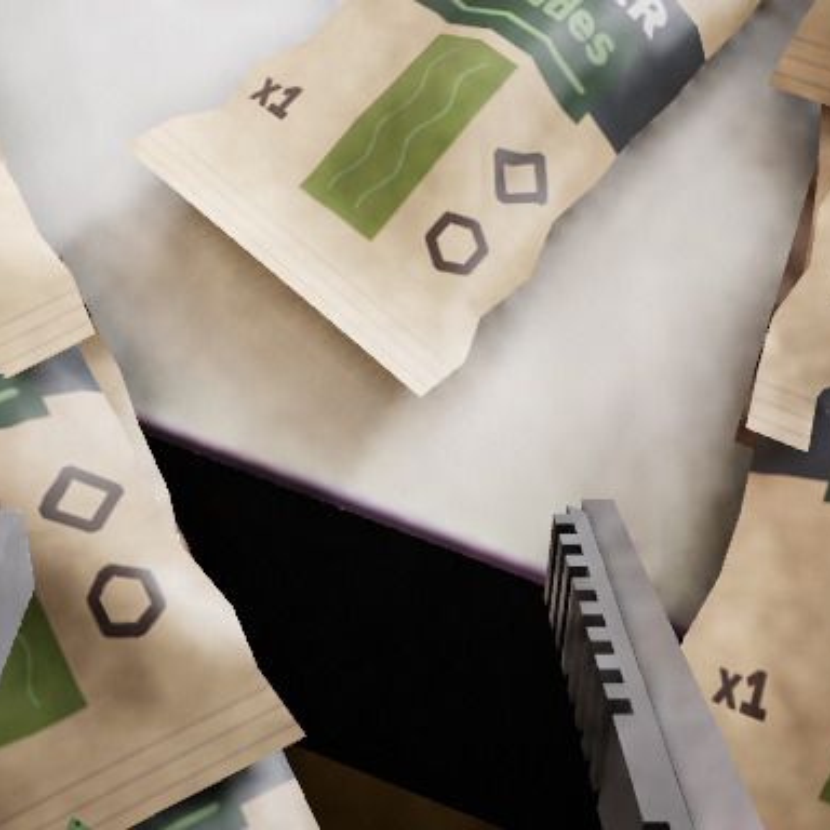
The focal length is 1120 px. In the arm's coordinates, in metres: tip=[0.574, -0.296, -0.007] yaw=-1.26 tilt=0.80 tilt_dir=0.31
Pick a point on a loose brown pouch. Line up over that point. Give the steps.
Loose brown pouch: at (411, 212)
Where the gripper would land: (302, 604)
Offset right in the image: about 0.017 m
Offset up in the image: about 0.064 m
Image right, in the arm's axes = (cos(yaw), sin(yaw)) = (cos(-1.26), sin(-1.26)) = (0.306, -0.952)
Image up, in the arm's axes = (-sin(yaw), cos(yaw)) = (0.952, 0.306)
Move = offset right * image right + offset up * image up = 0.017 * (0.306, -0.952) + 0.064 * (0.952, 0.306) = (0.066, 0.003) m
Target = tip + move = (0.574, -0.296) + (0.066, 0.003) = (0.640, -0.293) m
Length of the move = sqrt(0.066^2 + 0.003^2) = 0.066 m
Lined up before moving (within 0.02 m)? 0.066 >= 0.02, so no
